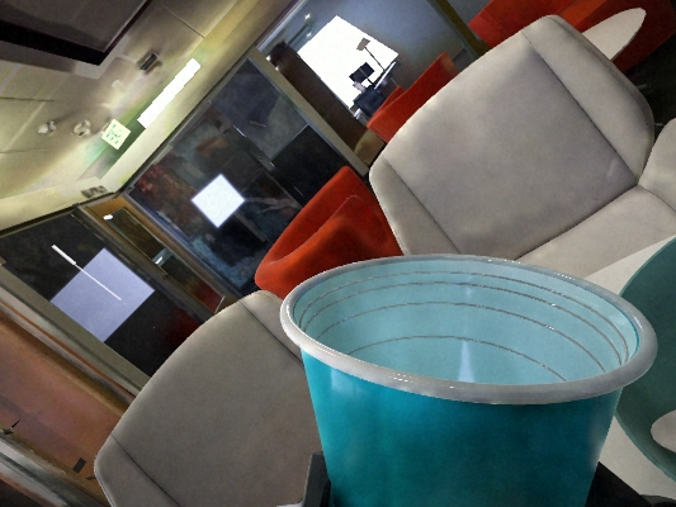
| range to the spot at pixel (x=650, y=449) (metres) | 0.173 |
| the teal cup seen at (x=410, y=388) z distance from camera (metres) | 0.080 |
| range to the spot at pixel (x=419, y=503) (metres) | 0.096 |
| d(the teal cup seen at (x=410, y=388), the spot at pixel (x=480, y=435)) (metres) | 0.018 |
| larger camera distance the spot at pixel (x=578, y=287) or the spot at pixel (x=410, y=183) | spot at pixel (x=410, y=183) |
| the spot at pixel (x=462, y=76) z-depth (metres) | 0.997 |
